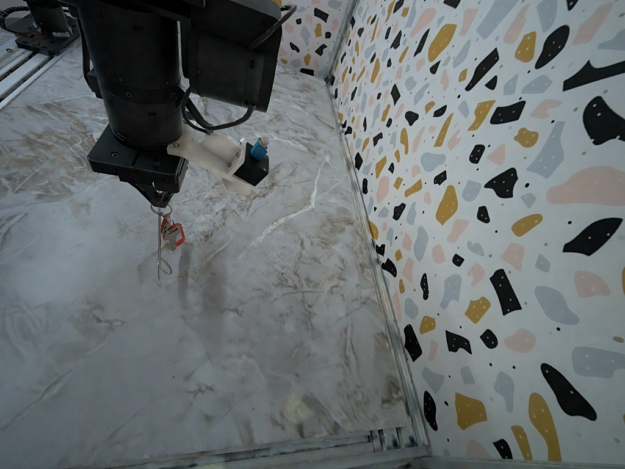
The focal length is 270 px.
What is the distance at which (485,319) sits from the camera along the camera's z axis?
349 mm

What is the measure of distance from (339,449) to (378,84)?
78.4 centimetres

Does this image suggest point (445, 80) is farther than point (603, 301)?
Yes

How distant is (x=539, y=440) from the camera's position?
277 millimetres

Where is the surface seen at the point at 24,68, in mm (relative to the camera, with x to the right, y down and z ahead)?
(-612, -352, 565)

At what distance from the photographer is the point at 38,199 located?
0.41 m

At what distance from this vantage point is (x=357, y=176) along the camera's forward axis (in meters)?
0.76

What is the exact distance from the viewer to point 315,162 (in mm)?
697

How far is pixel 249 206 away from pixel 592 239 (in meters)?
0.49

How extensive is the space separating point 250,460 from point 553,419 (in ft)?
1.09

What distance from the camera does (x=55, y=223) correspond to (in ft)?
1.30

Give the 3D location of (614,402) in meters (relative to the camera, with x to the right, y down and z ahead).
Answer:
(0.262, 0.145, 0.230)

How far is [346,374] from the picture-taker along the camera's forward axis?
1.319ft

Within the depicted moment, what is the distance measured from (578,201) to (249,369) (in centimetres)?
43.1

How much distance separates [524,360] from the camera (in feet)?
0.98

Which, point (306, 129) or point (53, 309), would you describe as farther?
point (306, 129)

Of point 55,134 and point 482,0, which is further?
point 55,134
